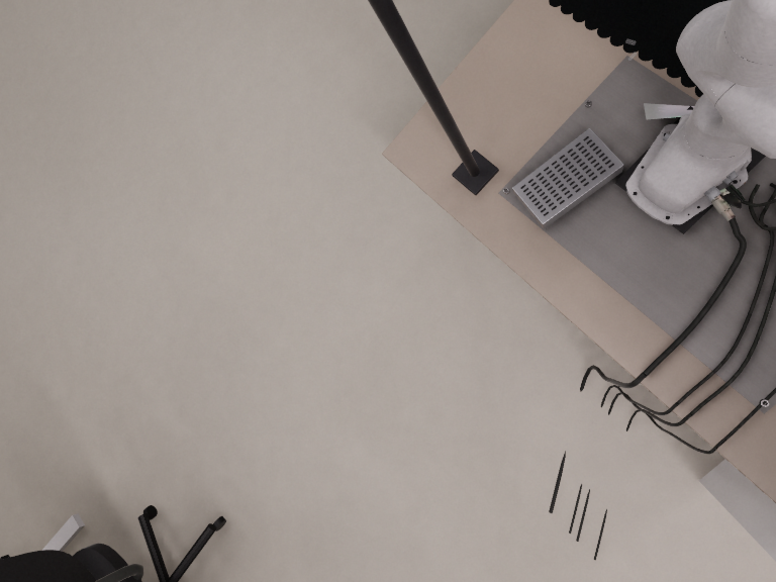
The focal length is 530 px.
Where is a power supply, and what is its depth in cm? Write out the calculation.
Pixel: (575, 169)
Edge pixels: (551, 156), (584, 199)
Span in the image = √((584 − 551)² + (199 − 156)²) = 54 px
Physical span ≈ 11.7 cm
Depth = focal length × physical span / span in the image = 530 × 11.7 / 54 = 114.8 cm
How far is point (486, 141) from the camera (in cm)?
128.4
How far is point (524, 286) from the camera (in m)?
1.856
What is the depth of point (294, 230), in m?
2.232
